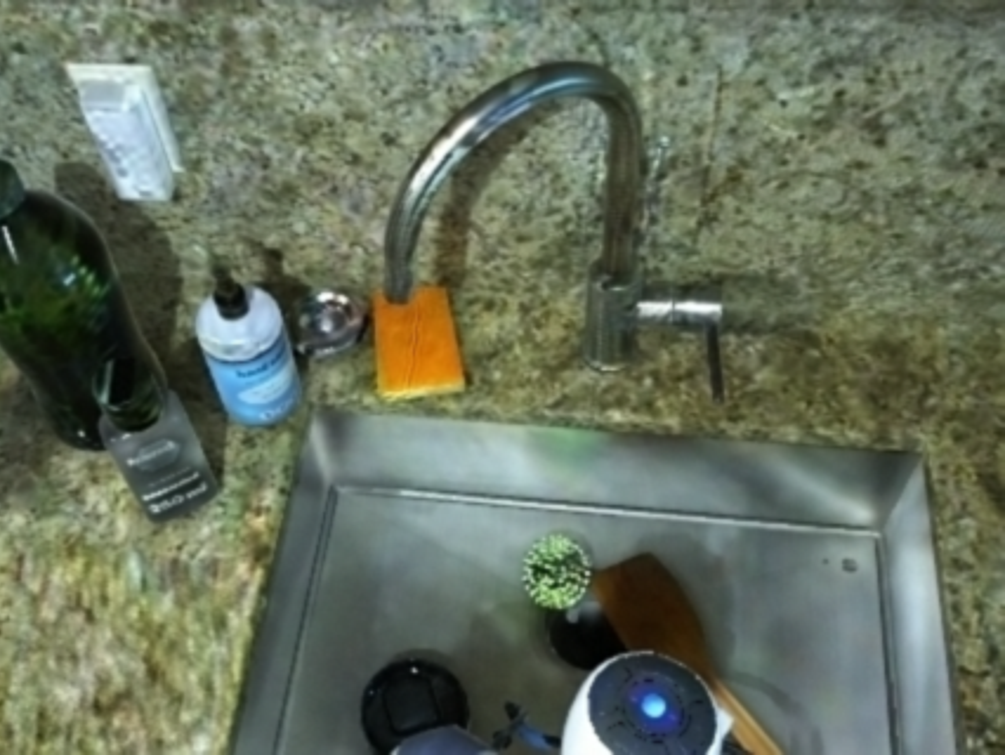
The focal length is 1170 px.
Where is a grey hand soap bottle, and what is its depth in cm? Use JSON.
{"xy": [187, 477], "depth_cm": 93.4}
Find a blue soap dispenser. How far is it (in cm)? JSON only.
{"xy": [258, 397], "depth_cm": 97.3}
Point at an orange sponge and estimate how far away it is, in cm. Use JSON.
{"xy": [404, 359], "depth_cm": 102.4}
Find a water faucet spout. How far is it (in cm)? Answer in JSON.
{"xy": [454, 135], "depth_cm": 71.3}
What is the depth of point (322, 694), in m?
1.04
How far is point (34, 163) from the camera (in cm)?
102.1
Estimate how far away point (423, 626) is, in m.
1.07
